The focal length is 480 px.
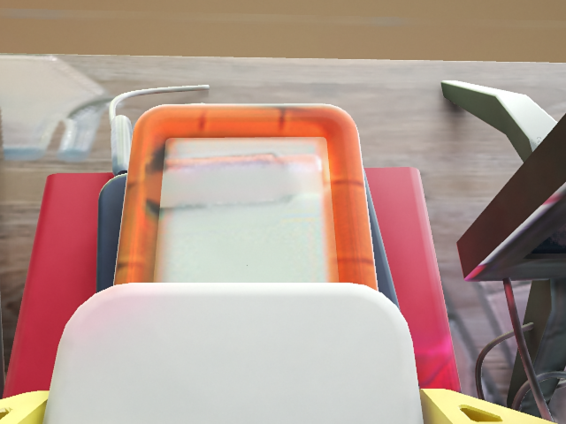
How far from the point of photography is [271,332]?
0.281 feet

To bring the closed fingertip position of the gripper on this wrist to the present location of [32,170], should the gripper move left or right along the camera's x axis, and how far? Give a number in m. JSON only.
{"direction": "left", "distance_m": 0.127}

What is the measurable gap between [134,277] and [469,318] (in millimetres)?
164

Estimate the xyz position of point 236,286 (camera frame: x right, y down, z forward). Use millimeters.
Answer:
(-9, 14, 90)

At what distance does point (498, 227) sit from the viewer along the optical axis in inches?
6.34

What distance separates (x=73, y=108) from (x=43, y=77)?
31 millimetres

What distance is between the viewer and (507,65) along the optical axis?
0.304 m

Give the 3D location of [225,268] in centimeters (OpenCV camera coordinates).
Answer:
(-1.8, 1.8, 14.8)

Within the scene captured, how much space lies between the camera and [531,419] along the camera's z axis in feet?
0.244

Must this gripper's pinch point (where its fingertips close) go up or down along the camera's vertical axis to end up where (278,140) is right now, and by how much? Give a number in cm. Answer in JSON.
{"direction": "up", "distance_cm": 6.3}

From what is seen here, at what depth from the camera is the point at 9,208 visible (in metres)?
0.250

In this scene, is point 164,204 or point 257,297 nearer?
point 257,297

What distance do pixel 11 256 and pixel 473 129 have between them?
261 mm

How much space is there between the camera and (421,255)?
19.6 centimetres

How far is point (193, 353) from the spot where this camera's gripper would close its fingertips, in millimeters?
16

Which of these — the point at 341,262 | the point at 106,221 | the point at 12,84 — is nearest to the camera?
the point at 341,262

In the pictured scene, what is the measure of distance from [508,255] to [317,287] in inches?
4.27

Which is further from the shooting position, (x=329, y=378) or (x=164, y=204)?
(x=164, y=204)

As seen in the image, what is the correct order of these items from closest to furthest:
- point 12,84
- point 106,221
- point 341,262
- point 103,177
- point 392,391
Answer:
point 392,391 < point 341,262 < point 106,221 < point 103,177 < point 12,84

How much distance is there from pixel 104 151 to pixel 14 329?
101mm

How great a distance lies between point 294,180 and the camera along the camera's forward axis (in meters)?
0.163

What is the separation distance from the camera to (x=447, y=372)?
0.577 ft

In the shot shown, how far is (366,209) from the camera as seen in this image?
158 millimetres

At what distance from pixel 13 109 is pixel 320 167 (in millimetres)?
205

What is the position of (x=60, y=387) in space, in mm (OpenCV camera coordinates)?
(-37, 29, 80)

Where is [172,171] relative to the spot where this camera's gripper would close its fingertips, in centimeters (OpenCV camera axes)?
(-3.0, -5.1, 7.3)

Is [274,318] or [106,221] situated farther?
[106,221]
